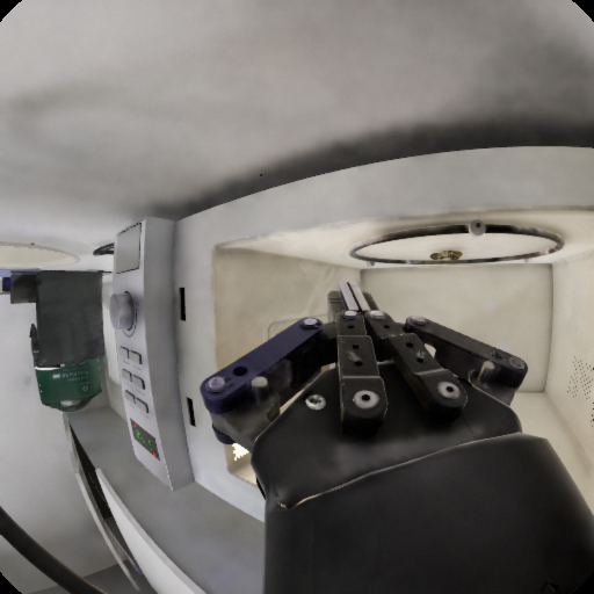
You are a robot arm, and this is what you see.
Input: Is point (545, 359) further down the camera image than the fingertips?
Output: Yes.
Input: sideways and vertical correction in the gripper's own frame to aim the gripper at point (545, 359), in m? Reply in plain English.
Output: The sideways and vertical offset from the gripper's axis to point (545, 359) is 0.298 meters to the right and 0.113 meters down.
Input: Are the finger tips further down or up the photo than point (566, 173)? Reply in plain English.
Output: In the photo, the finger tips appear further down.
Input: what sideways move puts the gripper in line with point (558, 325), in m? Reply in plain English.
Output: Relative to the jaws, the side-to-side position of point (558, 325) is 0.286 meters to the right.
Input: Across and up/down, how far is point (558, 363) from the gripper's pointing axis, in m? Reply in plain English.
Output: The alignment correction needed for point (558, 363) in the gripper's frame is 0.279 meters to the right and 0.094 meters down.
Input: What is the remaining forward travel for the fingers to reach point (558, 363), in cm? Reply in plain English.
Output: The approach depth from the fingertips to point (558, 363) is about 1.1 centimeters.
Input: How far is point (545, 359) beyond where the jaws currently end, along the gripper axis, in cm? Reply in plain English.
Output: The axial distance from the jaws to point (545, 359) is 4.4 centimeters.
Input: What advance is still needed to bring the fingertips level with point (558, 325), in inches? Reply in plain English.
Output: The along-axis distance from the fingertips to point (558, 325) works out to 1.6 inches.
